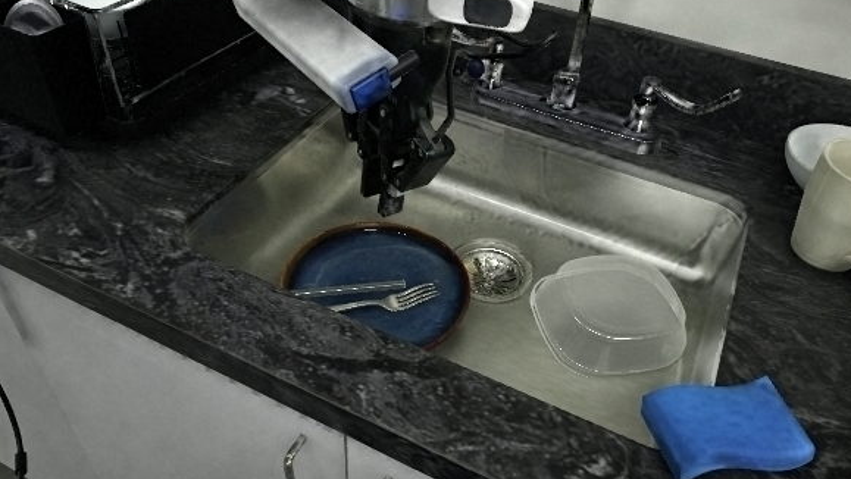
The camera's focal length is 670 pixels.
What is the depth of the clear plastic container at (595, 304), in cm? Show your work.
Physical span ≈ 17.1 cm
Opposite edges: (533, 314), (684, 314)
Span in the image = 684 - 533 = 151 px
Distance = focal length × physical span / span in the image = 670 × 17.1 / 151 = 75.9 cm
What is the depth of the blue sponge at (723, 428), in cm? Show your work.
Physical span ≈ 11.6 cm
Opposite edges: (654, 438), (795, 418)
Span in the image = √((795 - 654)² + (438 - 418)²) = 142 px
Distance = focal length × physical span / span in the image = 670 × 11.6 / 142 = 54.7 cm
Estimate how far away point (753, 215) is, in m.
0.75
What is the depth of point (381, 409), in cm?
53.7
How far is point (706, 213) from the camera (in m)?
0.82
